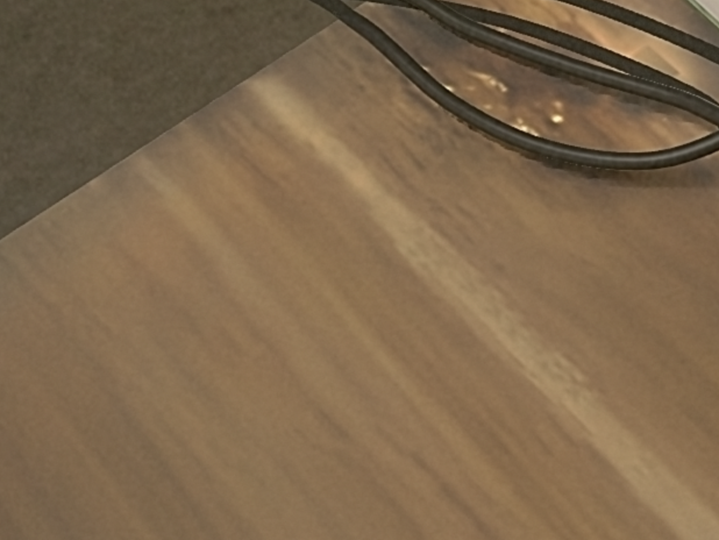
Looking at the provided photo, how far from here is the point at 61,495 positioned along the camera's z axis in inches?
40.08

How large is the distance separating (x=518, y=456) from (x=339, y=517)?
0.149ft

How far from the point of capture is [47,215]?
107.0 centimetres

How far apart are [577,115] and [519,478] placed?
11.1 cm

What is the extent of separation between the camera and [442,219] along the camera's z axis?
1.054m

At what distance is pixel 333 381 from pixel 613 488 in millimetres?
77

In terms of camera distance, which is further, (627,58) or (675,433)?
(627,58)

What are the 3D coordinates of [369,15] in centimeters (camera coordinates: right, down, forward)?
(0.3, -6.6, 109.7)

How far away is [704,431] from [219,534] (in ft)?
0.389

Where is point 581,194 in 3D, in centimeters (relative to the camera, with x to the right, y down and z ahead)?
(5.6, -1.9, 105.3)

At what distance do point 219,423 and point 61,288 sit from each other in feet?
0.198

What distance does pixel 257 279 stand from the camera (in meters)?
1.050

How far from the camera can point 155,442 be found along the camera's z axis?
102.4 centimetres

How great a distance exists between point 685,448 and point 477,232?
0.085 meters

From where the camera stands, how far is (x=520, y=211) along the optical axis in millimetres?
1053

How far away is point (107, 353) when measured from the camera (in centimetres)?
104.2

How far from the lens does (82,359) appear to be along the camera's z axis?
1042mm

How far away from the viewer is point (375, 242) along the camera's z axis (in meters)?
1.052

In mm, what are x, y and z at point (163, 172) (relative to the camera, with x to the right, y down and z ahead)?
(-50, -25, 1074)
